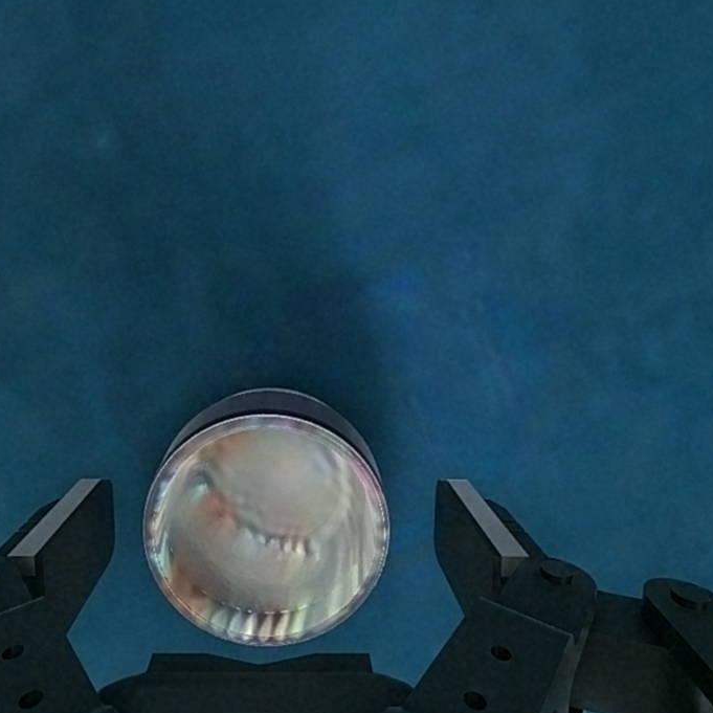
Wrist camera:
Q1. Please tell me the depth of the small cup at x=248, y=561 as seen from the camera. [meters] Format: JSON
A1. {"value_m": 0.154}

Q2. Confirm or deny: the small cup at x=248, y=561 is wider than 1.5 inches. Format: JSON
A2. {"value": true}

